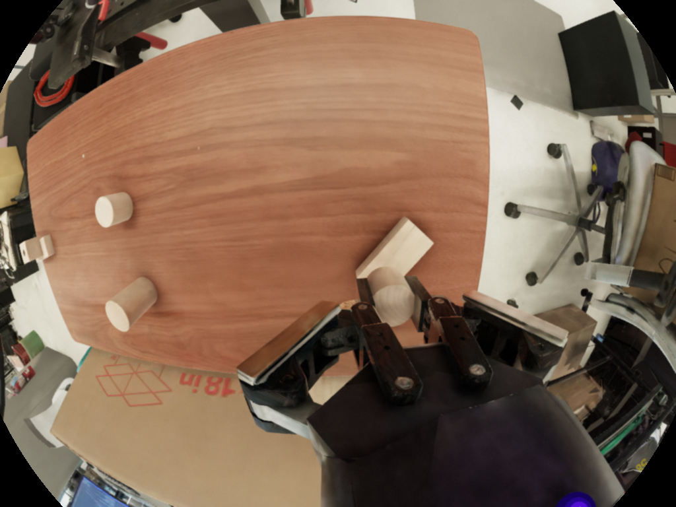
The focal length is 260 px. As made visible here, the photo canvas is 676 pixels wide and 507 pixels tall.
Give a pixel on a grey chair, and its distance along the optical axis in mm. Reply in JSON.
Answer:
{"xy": [625, 205], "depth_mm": 416}

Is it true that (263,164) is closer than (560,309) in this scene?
Yes

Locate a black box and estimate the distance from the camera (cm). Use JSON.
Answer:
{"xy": [585, 103], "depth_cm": 66.7}

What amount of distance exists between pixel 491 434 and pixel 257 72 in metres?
0.23

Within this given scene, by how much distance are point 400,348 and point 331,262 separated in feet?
0.43

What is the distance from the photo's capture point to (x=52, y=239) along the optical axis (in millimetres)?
198

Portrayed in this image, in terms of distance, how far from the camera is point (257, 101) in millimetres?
168

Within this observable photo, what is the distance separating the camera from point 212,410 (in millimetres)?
231

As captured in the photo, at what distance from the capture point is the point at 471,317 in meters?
0.12

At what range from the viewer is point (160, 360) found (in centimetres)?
25.1

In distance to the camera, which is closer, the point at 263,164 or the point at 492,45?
the point at 263,164

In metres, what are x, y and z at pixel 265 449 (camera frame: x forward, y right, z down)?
(0.197, -0.072, 0.194)

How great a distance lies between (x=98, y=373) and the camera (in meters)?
0.24

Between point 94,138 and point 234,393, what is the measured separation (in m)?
0.33

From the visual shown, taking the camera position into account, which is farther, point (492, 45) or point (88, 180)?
point (492, 45)

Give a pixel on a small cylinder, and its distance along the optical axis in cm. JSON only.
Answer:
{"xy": [113, 206], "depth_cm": 16.4}

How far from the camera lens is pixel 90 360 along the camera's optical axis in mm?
256

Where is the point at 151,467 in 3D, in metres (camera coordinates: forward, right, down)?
(0.155, -0.201, 0.230)

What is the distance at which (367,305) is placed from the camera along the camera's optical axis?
126 mm

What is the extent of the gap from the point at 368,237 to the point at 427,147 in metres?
0.09

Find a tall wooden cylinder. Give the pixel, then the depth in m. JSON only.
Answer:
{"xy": [128, 301], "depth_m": 0.170}
